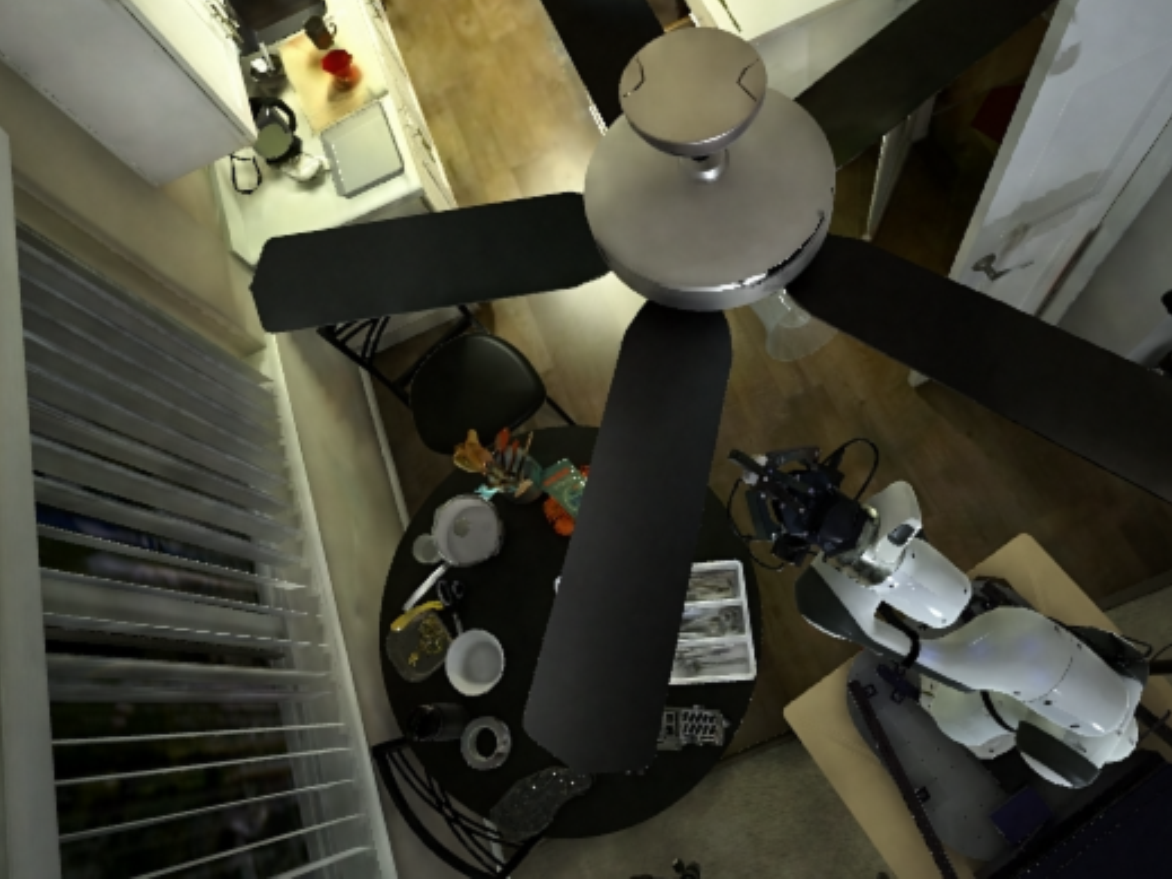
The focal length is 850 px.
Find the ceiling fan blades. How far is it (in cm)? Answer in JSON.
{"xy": [660, 373], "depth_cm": 101.3}
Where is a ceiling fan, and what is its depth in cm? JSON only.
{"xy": [748, 215], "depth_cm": 94.6}
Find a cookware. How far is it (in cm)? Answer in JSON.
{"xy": [459, 534], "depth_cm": 234.2}
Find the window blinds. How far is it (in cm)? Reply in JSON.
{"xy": [14, 344], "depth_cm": 149.3}
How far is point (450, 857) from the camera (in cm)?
206.3
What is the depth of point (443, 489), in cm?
254.3
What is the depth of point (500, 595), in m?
2.383
